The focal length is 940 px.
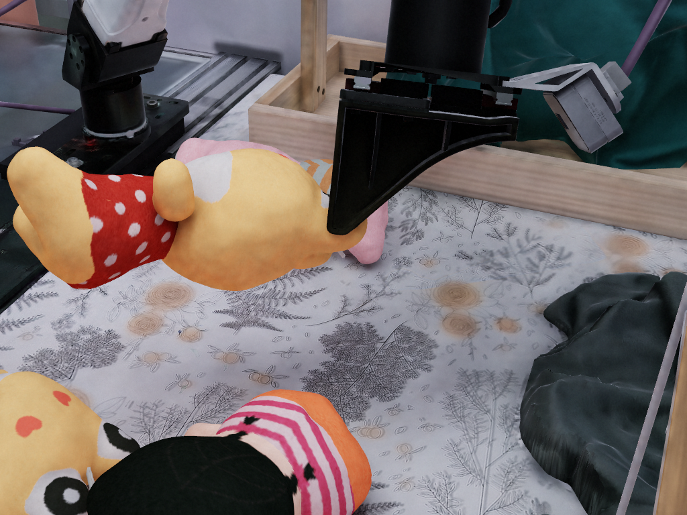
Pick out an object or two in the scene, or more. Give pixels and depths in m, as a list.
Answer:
- yellow stuffed toy (82, 222): 0.506 m

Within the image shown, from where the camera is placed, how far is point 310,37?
101.0 cm

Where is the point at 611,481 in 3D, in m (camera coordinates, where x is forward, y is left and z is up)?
(0.571, -0.163, -0.137)

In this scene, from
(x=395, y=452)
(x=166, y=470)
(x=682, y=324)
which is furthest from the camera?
(x=395, y=452)

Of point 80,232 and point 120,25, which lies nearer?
point 80,232

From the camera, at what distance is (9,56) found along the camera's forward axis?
122.2 centimetres

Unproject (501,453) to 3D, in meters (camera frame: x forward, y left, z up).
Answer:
(0.636, -0.107, -0.133)

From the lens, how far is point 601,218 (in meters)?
0.884

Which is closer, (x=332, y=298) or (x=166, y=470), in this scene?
(x=166, y=470)

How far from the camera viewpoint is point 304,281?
80.2 cm

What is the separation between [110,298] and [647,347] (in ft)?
1.396

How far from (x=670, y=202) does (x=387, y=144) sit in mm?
413

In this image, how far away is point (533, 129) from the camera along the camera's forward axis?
946 millimetres

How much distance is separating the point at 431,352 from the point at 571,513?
176 mm

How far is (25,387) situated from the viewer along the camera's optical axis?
563mm

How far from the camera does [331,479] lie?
543 mm

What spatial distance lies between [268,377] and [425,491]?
15.5 centimetres

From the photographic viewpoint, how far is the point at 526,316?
30.14 inches
